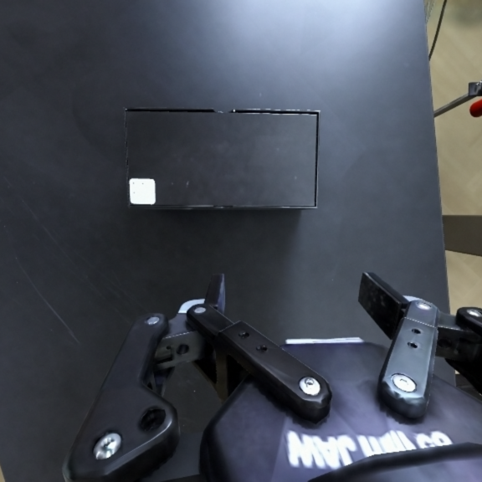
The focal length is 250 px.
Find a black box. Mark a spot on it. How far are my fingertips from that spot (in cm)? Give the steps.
Where the fingertips would meet: at (289, 278), depth ≈ 16.9 cm
Black box: at (228, 171), depth ≈ 25.8 cm
Ahead = object depth - fingertip depth = 25.8 - 16.9 = 8.9 cm
Right of the fingertips ≈ -4.9 cm
Down from the fingertips ≈ -9.6 cm
Straight-line distance = sqrt(ahead^2 + right^2 + down^2) = sqrt(8.9^2 + (-4.9)^2 + (-9.6)^2) = 14.0 cm
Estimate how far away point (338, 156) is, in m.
0.334
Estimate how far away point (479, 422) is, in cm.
6.4
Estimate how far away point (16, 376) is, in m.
0.352
